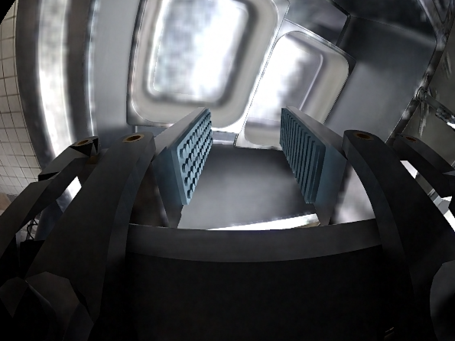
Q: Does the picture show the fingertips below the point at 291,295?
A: No.
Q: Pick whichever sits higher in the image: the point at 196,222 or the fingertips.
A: The fingertips are higher in the image.
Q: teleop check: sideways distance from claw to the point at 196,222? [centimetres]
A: Estimate: 9.0 centimetres to the left.
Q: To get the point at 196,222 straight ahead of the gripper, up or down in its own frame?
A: It's down in the gripper's frame.
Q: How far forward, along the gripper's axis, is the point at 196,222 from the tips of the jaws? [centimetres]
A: The point at 196,222: 14.7 centimetres.
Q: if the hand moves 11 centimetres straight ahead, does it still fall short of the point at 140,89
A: yes
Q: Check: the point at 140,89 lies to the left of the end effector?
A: yes
